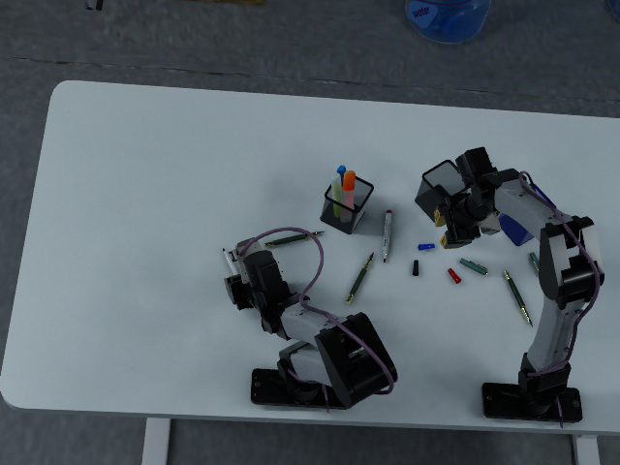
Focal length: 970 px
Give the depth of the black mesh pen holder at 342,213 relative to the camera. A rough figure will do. roughly 2.0 m
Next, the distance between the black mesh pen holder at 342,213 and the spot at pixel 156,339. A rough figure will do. roughly 0.5 m
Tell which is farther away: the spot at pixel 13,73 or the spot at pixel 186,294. the spot at pixel 13,73
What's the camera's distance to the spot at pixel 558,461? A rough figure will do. roughly 2.9 m
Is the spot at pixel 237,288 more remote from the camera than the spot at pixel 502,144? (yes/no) no
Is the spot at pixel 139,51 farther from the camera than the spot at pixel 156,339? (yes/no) yes
